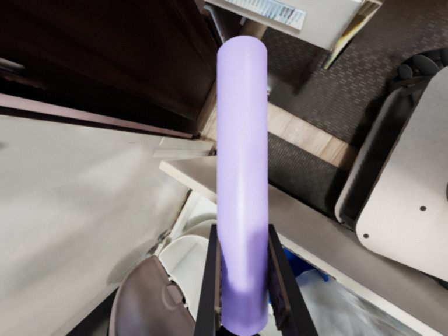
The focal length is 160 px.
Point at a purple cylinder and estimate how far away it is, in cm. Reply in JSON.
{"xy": [244, 89], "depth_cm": 9.2}
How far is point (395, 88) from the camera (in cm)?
56.1
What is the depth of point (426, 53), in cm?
47.9
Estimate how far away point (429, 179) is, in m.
0.391
